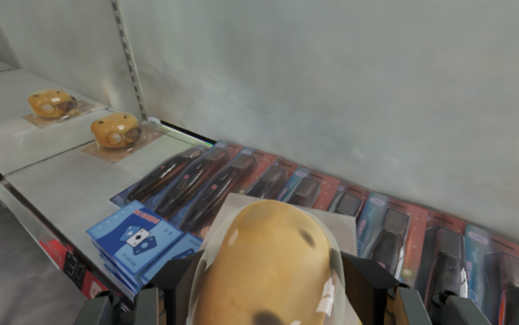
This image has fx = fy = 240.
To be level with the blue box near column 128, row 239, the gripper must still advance 91 mm.
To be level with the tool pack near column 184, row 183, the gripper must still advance 206 mm.
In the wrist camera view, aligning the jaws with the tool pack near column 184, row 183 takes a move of 120 mm to the left and 19 mm up.
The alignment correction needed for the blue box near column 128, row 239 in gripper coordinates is 142 mm to the left and 26 mm down.
